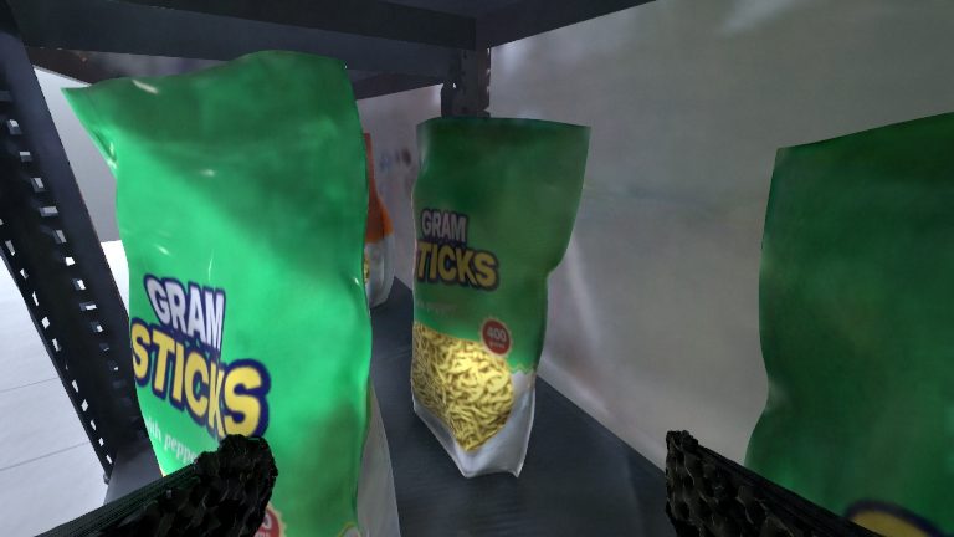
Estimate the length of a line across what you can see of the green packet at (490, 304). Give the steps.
Actual size ≈ 26.7 cm
Edges: (478, 475), (504, 118)
Apparent size = sqrt((504 - 478)^2 + (475 - 118)^2) = 358 px
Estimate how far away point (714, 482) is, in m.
0.069
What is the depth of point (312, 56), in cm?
8.7
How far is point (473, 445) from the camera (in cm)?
28.2
